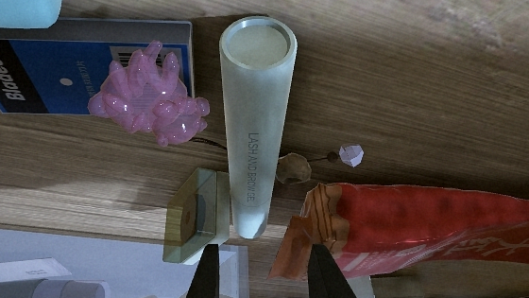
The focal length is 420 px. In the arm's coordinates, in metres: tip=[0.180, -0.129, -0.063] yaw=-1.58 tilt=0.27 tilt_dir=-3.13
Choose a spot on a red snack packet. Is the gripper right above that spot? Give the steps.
Red snack packet: at (464, 232)
Spot straight below the gripper: (261, 180)
Offset right in the image ≈ 0.074 m
Offset up in the image ≈ -0.032 m
Image right, in the arm's axes = (cos(yaw), sin(yaw)) = (cos(-1.58), sin(-1.58)) = (-0.009, -1.000)
Image up, in the arm's axes = (-sin(yaw), cos(yaw)) = (1.000, -0.009)
Move = offset right · image right + offset up · image up = 0.074 · (-0.009, -1.000) + (-0.032) · (1.000, -0.009) = (-0.033, -0.074) m
Target = tip + move = (0.180, -0.129) + (-0.033, -0.074) = (0.147, -0.203) m
Distance to move = √((-0.033)² + (-0.074)²) = 0.081 m
Lined up (within 0.02 m)? 0.081 ≥ 0.02, so no
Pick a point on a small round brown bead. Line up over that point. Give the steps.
Small round brown bead: at (290, 164)
Spot straight below the gripper: (261, 180)
Offset right in the image ≈ 0.010 m
Offset up in the image ≈ -0.008 m (measured in the arm's xy plane; from this camera angle, the point appears above the landing spot)
Image right, in the arm's axes = (cos(yaw), sin(yaw)) = (cos(-1.58), sin(-1.58)) = (-0.009, -1.000)
Image up, in the arm's axes = (-sin(yaw), cos(yaw)) = (1.000, -0.009)
Move = offset right · image right + offset up · image up = 0.010 · (-0.009, -1.000) + (-0.008) · (1.000, -0.009) = (-0.008, -0.010) m
Target = tip + move = (0.180, -0.129) + (-0.008, -0.010) = (0.172, -0.139) m
Distance to move = √((-0.008)² + (-0.010)²) = 0.013 m
Lined up already (within 0.02 m)? 0.013 < 0.02, so yes
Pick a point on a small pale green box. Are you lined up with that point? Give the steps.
Small pale green box: at (208, 222)
Spot straight below the gripper: (261, 180)
Offset right in the image ≈ -0.017 m
Offset up in the image ≈ -0.021 m
Image right, in the arm's axes = (cos(yaw), sin(yaw)) = (cos(-1.58), sin(-1.58)) = (-0.009, -1.000)
Image up, in the arm's axes = (-sin(yaw), cos(yaw)) = (1.000, -0.009)
Move = offset right · image right + offset up · image up = -0.017 · (-0.009, -1.000) + (-0.021) · (1.000, -0.009) = (-0.021, 0.017) m
Target = tip + move = (0.180, -0.129) + (-0.021, 0.017) = (0.159, -0.112) m
Distance to move = √((-0.021)² + 0.017²) = 0.027 m
Lined up (within 0.02 m)? 0.027 ≥ 0.02, so no
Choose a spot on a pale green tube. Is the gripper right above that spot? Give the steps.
Pale green tube: at (263, 51)
Spot straight below the gripper: (261, 180)
Offset right in the image ≈ -0.002 m
Offset up in the image ≈ 0.051 m
Image right, in the arm's axes = (cos(yaw), sin(yaw)) = (cos(-1.58), sin(-1.58)) = (-0.009, -1.000)
Image up, in the arm's axes = (-sin(yaw), cos(yaw)) = (1.000, -0.009)
Move = offset right · image right + offset up · image up = -0.002 · (-0.009, -1.000) + 0.051 · (1.000, -0.009) = (0.051, 0.002) m
Target = tip + move = (0.180, -0.129) + (0.051, 0.002) = (0.231, -0.127) m
Distance to move = √(0.051² + 0.002²) = 0.051 m
Lined up (within 0.02 m)? 0.051 ≥ 0.02, so no
